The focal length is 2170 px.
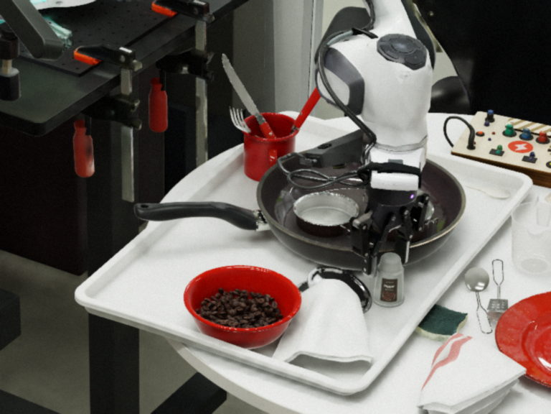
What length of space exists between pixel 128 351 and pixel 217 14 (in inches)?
23.75

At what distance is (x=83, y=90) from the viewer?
3184mm

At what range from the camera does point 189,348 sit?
2.98 metres

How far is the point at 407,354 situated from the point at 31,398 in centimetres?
130.8

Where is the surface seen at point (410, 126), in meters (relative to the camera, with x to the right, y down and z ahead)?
(0.181, -0.108, 2.920)

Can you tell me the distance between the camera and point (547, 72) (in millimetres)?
4065

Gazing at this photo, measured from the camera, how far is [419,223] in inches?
120.79

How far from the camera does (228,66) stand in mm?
3392

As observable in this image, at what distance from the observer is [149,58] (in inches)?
129.99

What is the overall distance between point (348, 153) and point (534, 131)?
580mm

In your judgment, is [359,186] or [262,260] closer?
[359,186]

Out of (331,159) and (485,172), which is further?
(485,172)

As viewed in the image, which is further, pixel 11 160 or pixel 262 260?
pixel 11 160

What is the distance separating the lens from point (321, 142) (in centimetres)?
348.5

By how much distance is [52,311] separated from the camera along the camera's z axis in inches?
172.08

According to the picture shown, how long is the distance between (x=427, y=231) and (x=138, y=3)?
1.965 feet

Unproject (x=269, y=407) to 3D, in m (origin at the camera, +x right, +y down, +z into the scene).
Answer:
(-0.008, 0.267, 2.889)
